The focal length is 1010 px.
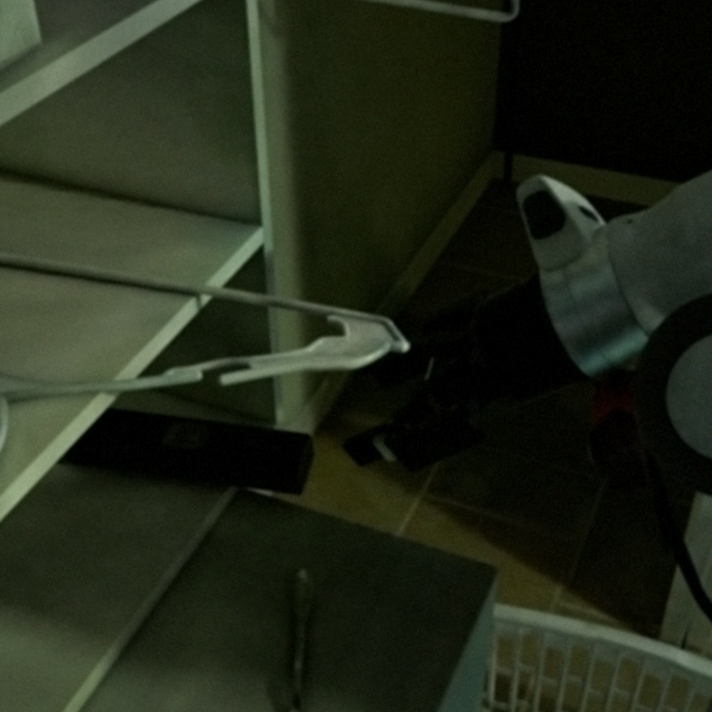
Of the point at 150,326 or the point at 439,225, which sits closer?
the point at 150,326

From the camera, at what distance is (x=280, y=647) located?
0.662 metres

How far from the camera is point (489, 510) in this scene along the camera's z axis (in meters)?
1.871

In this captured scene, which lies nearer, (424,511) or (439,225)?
(424,511)

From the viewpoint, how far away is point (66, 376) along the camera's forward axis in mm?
578

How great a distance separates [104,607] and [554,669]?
109.3 centimetres

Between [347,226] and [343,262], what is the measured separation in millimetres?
73

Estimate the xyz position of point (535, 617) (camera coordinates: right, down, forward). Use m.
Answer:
(0.245, 0.358, 1.362)

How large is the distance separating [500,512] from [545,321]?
130.5 cm

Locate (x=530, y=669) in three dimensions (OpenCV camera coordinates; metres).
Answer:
(0.245, 0.439, 1.391)

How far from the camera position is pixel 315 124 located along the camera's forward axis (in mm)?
1750

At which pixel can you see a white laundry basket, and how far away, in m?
(635, 645), 1.320 m

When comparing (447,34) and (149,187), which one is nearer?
(149,187)

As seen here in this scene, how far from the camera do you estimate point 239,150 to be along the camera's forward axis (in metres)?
0.687

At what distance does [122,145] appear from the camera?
725 millimetres

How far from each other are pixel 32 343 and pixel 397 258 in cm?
176.0

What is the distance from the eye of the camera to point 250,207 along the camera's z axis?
0.710 meters

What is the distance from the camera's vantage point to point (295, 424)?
6.417 ft
